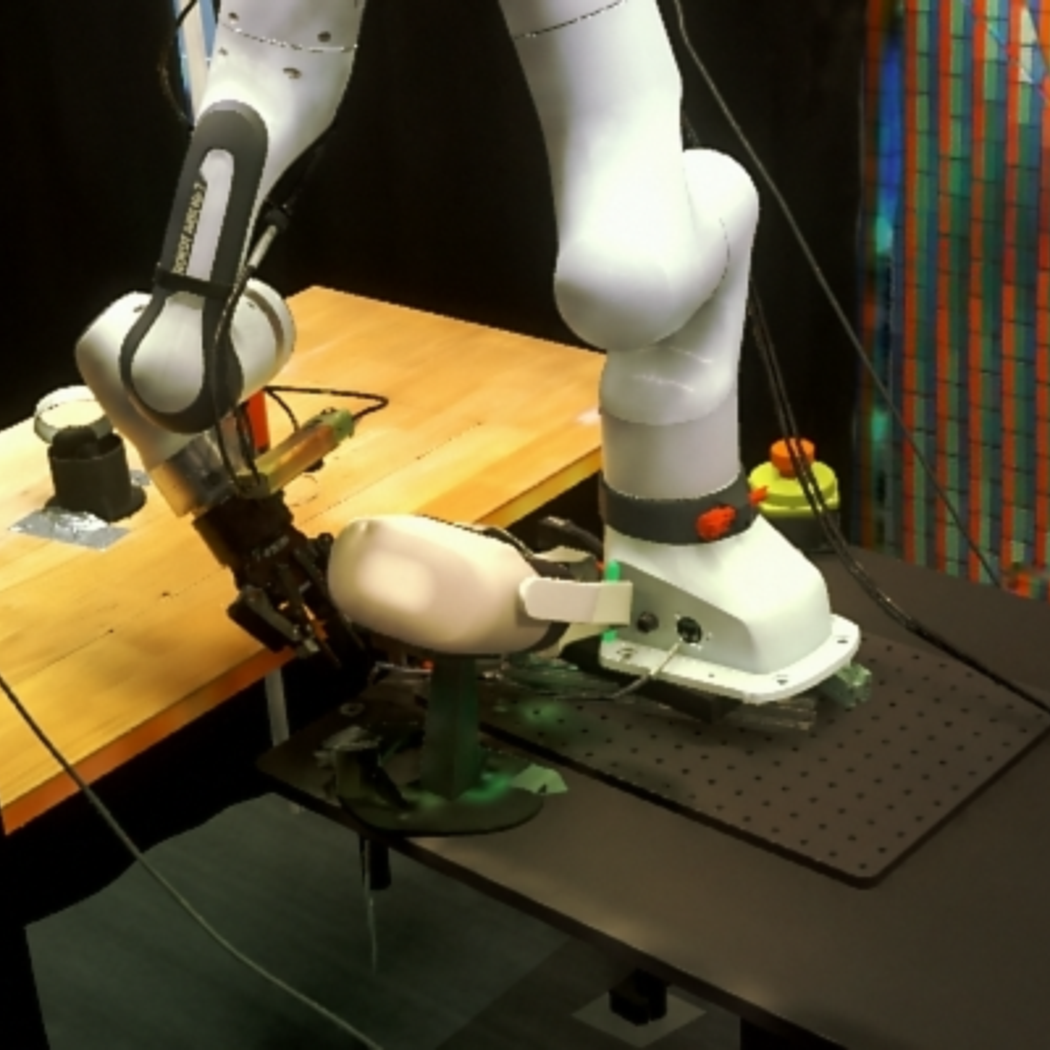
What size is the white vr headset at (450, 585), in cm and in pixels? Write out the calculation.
Actual span ≈ 24.1 cm
Edge pixels: (328, 559), (629, 623)
Apparent span = sqrt((629 - 328)^2 + (623 - 559)^2) = 308 px
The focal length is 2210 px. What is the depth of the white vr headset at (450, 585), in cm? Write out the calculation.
Depth = focal length * actual span / apparent span = 2210 * 24.1 / 308 = 172.9 cm
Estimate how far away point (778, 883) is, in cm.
162.0
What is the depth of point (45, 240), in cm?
280.7
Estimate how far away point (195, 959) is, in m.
2.98
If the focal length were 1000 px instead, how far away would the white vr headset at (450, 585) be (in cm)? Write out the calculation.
Depth = focal length * actual span / apparent span = 1000 * 24.1 / 308 = 78.2 cm
